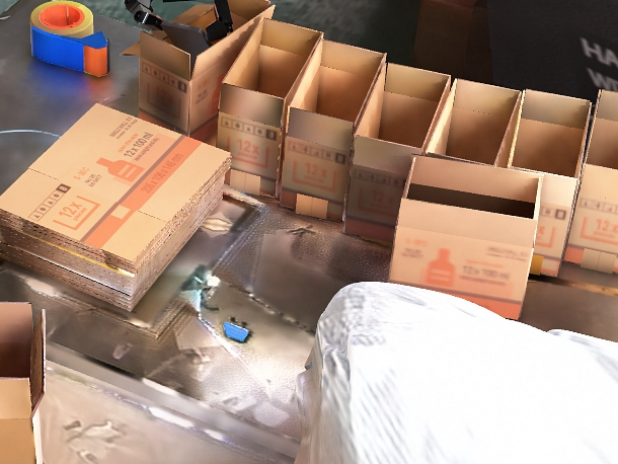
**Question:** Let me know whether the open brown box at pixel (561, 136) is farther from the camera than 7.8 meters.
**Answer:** nope

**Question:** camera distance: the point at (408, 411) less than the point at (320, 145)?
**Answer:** yep

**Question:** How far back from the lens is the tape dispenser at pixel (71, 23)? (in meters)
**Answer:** Looks like 3.43 meters.

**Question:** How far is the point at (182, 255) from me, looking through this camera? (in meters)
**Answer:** Maybe 3.00 meters.

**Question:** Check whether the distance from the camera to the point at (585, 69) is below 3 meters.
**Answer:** nope

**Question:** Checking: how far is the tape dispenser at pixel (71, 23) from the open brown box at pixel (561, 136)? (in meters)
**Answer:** The distance is about 0.93 meters.

